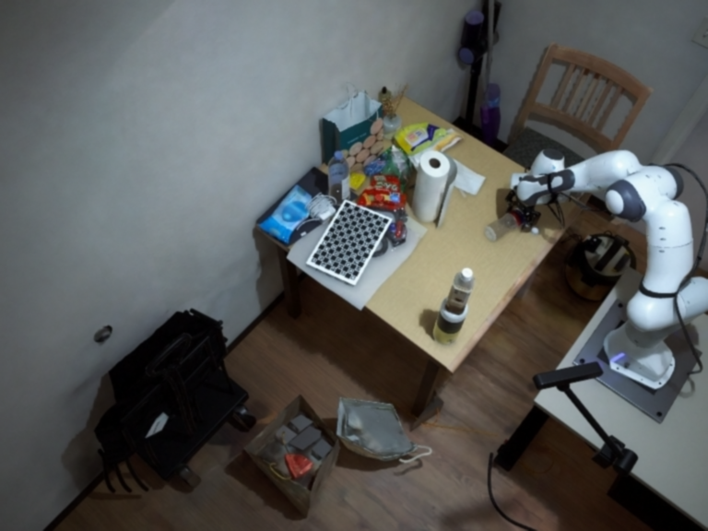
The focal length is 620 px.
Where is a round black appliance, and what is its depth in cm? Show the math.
Position in the image: (593, 264)
Edge pixels: (563, 270), (636, 264)
Size in pixels = √((636 - 563)² + (270 - 264)²) = 73 px
Physical size ≈ 33.7 cm
Depth = focal length × physical size / size in pixels = 620 × 33.7 / 73 = 286.2 cm
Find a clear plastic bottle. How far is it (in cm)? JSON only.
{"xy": [491, 229], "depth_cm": 226.9}
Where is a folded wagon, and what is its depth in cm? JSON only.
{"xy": [162, 386], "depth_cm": 207.6}
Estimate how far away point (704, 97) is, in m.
2.513
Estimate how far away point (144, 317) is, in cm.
212.7
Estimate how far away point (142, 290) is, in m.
2.024
